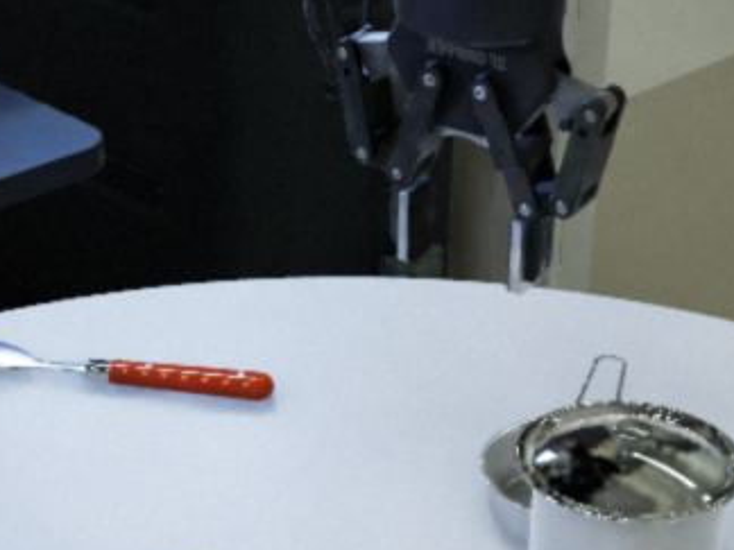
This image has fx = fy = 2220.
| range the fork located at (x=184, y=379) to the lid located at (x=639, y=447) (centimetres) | 32 |
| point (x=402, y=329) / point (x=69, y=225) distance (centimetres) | 124 |
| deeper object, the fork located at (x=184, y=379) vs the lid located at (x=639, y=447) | fork |
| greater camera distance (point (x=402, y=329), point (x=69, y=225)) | point (x=69, y=225) |
